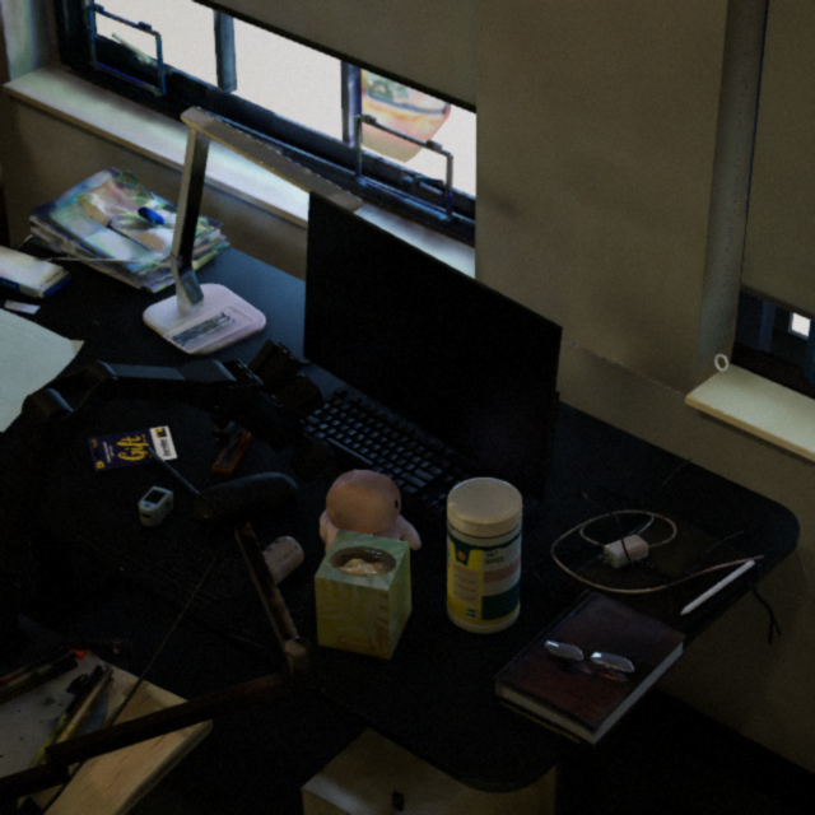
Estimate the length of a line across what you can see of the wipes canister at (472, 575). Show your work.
Physical size: about 10.6 cm
Opposite edges: (447, 575), (519, 577)
Apparent size = sqrt((519 - 447)^2 + (577 - 575)^2) = 72 px
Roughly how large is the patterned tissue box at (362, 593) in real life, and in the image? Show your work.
Physical size: about 17.1 cm
Opposite edges: (352, 651), (373, 536)
Apparent size = sqrt((373 - 352)^2 + (651 - 536)^2) = 117 px
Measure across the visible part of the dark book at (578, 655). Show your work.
Physical size: about 17.6 cm
Opposite edges: (547, 625), (634, 708)
Apparent size = sqrt((634 - 547)^2 + (708 - 625)^2) = 120 px
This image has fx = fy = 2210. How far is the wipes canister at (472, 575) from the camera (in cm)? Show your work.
Distance from the camera = focal length * physical size / apparent size = 2210 * 10.6 / 72 = 325.4 cm
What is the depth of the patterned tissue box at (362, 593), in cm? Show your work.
Distance from the camera = focal length * physical size / apparent size = 2210 * 17.1 / 117 = 323.0 cm
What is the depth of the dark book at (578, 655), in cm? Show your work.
Distance from the camera = focal length * physical size / apparent size = 2210 * 17.6 / 120 = 324.1 cm
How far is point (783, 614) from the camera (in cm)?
376.2
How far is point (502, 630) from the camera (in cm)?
326.2
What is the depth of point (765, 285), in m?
3.537
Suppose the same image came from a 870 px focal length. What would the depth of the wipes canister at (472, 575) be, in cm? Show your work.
Distance from the camera = focal length * physical size / apparent size = 870 * 10.6 / 72 = 128.1 cm
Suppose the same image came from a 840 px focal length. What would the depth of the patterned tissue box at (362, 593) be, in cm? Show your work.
Distance from the camera = focal length * physical size / apparent size = 840 * 17.1 / 117 = 122.8 cm
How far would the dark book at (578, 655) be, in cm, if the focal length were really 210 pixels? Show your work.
Distance from the camera = focal length * physical size / apparent size = 210 * 17.6 / 120 = 30.8 cm
